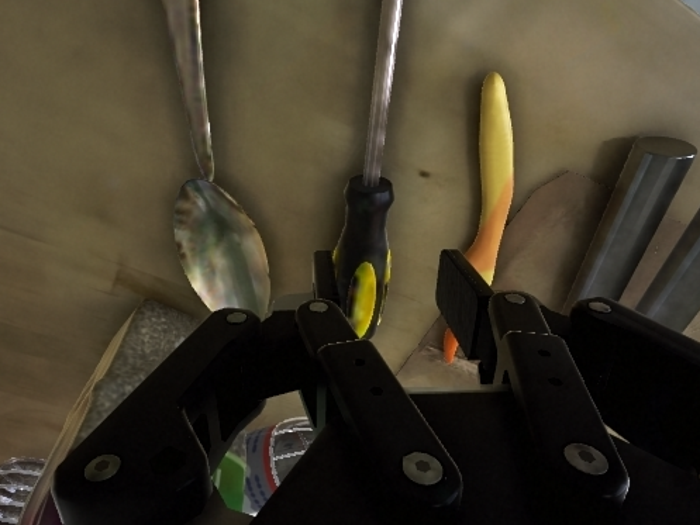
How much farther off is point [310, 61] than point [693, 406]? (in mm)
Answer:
around 62 millimetres
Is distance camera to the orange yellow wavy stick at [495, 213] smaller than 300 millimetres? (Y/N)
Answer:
Y
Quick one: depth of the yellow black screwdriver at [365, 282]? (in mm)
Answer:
around 209 millimetres
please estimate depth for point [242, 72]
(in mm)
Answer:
around 175 millimetres
